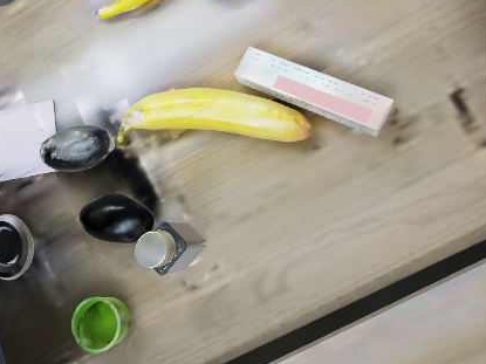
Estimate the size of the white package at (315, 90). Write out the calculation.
Physical size ≈ 14.3 cm
Endpoints: (240, 62), (386, 118)
Apparent size = √((386 - 240)² + (118 - 62)²) = 156 px
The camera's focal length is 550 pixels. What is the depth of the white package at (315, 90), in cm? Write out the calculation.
Depth = focal length × physical size / apparent size = 550 × 14.3 / 156 = 50.4 cm
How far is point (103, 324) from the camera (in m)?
0.528
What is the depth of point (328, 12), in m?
0.538
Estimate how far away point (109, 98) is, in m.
0.577
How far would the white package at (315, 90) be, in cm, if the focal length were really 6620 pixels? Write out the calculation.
Depth = focal length × physical size / apparent size = 6620 × 14.3 / 156 = 606.8 cm
